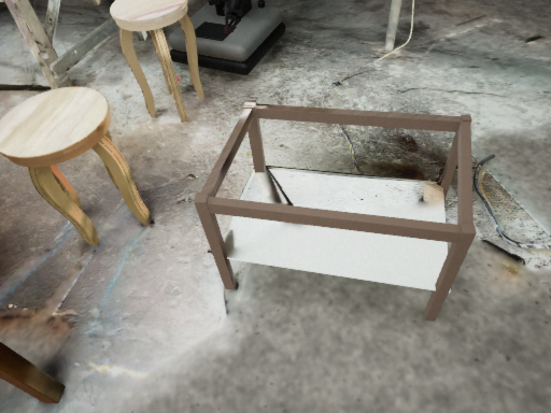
What distance is there between the grey wooden sawhorse at [39, 38] and the black cord at [484, 201]? Reply in plain English.
roughly 214 centimetres
If you measured from the camera, would the black cord at [484, 201] or point [60, 397] be closer? Reply in plain English.
The closer one is point [60, 397].
How far does the light wooden round top stool at [172, 12] lie from the point of view of this shot? Reply in plain English.
About 162 centimetres from the camera.
Depth check: which is nearer the camera, point [375, 203] or the grey wooden sawhorse at [39, 38]? Reply in plain English.
Point [375, 203] is in front.
From the long grey pole at [389, 46], how far is the light wooden round top stool at [172, 12]? Reply in plain English.
About 116 centimetres.
Need depth of the long grey pole at [389, 46] from the camera. Reply in plain English.
Close to 219 centimetres.
Which is the far one, point [351, 114] or point [215, 12]? Reply in plain English.
Probably point [215, 12].
